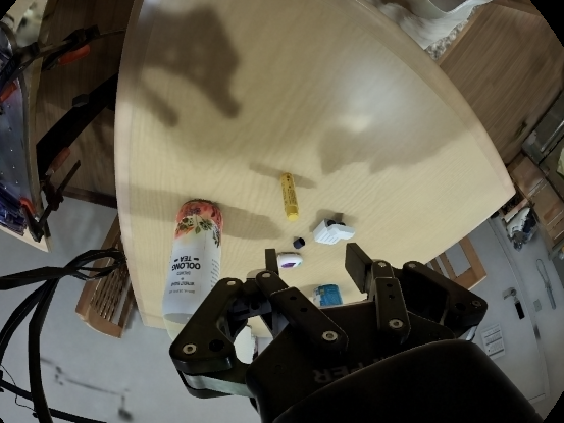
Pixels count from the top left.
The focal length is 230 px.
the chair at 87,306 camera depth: 500 millimetres.
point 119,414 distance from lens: 580 millimetres.
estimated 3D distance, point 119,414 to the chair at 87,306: 658 millimetres.
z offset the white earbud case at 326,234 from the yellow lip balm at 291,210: 115 millimetres.
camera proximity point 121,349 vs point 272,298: Point 272,298.
